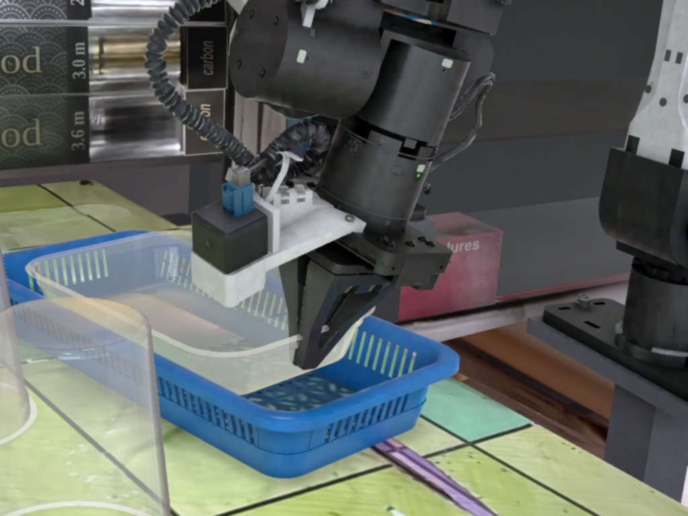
Depth estimate for the surface at (408, 368), please. In cm, please. A rough figure will do.
Answer: 74 cm.
Not the pixel distance, the real one: how far is the blue plastic basket at (336, 397) from the surface at (540, 416) in cm? A rough figure will do.
Answer: 59 cm.
Distance from camera: which is greater, the surface at (540, 416) or the blue plastic basket at (336, 397)?
Answer: The surface at (540, 416).
How far off is the surface at (461, 75) from whoever took this picture in cm? A rough figure will do.
Answer: 64 cm.
Which of the surface at (189, 12) and the surface at (675, 444) is at the greater distance from the camera?
Answer: The surface at (675, 444).
I'd like to know which is nearer the camera: the surface at (207, 379) or the surface at (344, 382).
Answer: The surface at (207, 379).
